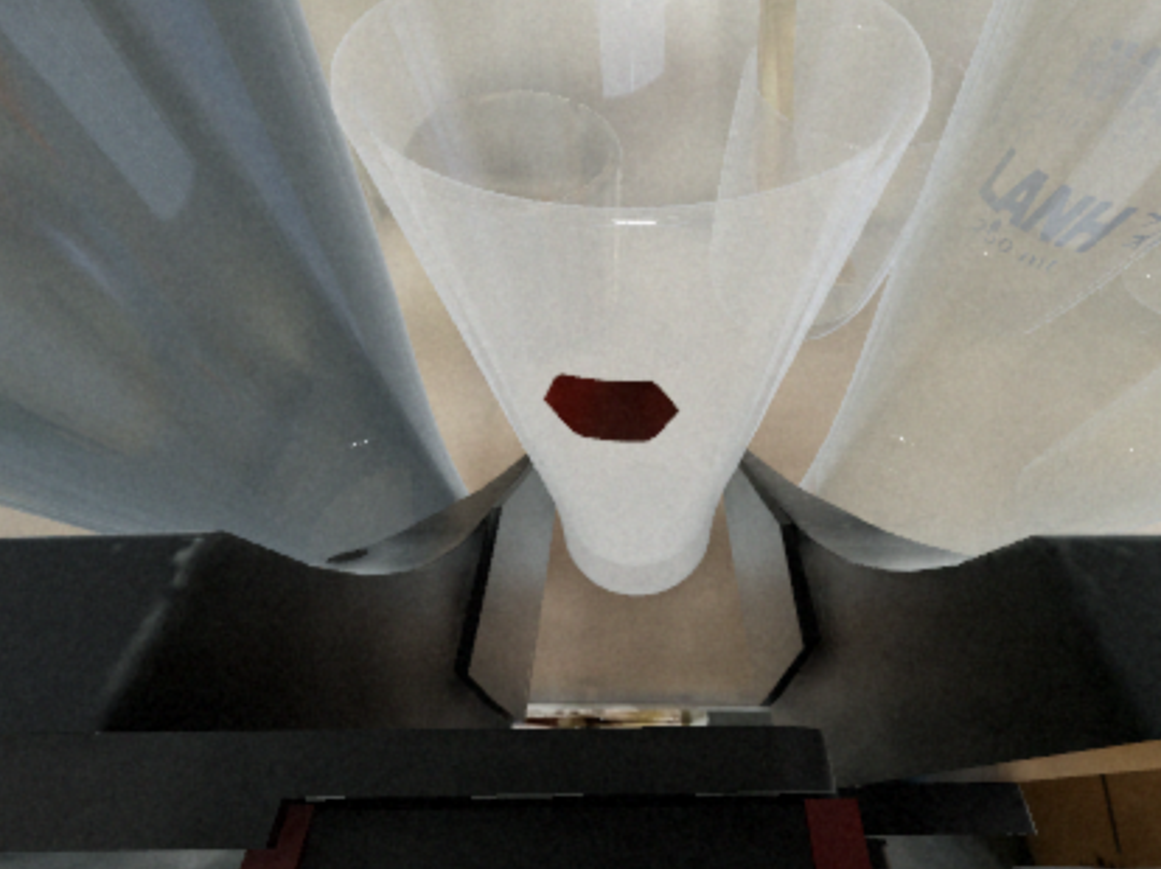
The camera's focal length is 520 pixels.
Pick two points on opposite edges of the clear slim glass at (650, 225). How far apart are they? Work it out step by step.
Physical size ≈ 5.5 cm
Opposite edges: (457, 330), (930, 76)
Size in pixels = sqrt((930 - 457)^2 + (330 - 76)^2) = 537 px
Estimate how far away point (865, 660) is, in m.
0.065
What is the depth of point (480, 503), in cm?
10.1
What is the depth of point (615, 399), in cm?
6.2
